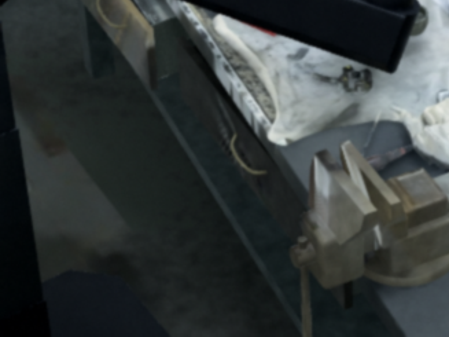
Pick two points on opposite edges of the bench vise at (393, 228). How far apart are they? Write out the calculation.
Real size ~ 19.6 cm
Opposite edges: (359, 152), (419, 284)
Size in pixels = sqrt((419 - 359)**2 + (284 - 152)**2) = 145 px
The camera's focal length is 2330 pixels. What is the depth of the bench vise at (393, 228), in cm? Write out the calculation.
Distance = focal length * real size / size in pixels = 2330 * 19.6 / 145 = 315.0 cm
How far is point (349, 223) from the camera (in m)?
3.00
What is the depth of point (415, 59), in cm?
346.4
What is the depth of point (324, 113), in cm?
337.3
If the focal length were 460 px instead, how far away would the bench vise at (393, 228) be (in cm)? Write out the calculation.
Distance = focal length * real size / size in pixels = 460 * 19.6 / 145 = 62.2 cm
